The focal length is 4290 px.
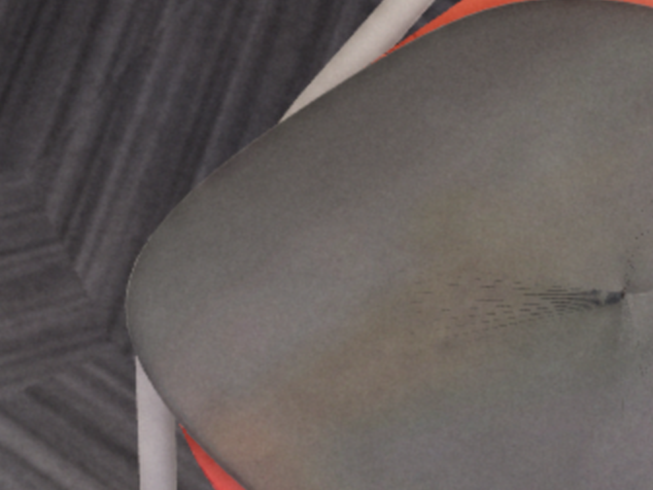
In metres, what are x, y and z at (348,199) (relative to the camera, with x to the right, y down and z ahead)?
(0.012, -0.025, 2.372)

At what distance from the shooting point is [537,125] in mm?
2399

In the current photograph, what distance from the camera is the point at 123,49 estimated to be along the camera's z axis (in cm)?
294.4

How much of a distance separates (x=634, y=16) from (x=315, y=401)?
312 mm

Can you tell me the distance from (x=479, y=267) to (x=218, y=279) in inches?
5.61

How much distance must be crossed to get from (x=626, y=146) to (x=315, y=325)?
0.687 feet

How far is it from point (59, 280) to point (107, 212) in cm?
6.2

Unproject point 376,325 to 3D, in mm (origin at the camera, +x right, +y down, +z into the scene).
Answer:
(27, 44, 2335)

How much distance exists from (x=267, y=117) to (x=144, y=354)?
597 millimetres

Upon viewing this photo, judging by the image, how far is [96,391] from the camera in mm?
2798

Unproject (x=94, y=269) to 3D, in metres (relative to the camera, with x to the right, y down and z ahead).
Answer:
(-0.154, 0.016, 2.849)

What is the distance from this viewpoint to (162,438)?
2465 millimetres

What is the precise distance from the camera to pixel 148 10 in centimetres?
296.1

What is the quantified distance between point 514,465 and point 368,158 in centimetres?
20.7

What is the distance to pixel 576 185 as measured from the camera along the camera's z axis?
2.38 metres

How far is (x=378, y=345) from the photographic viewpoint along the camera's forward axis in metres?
2.33

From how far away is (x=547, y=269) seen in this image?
2347 millimetres

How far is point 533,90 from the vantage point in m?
2.41
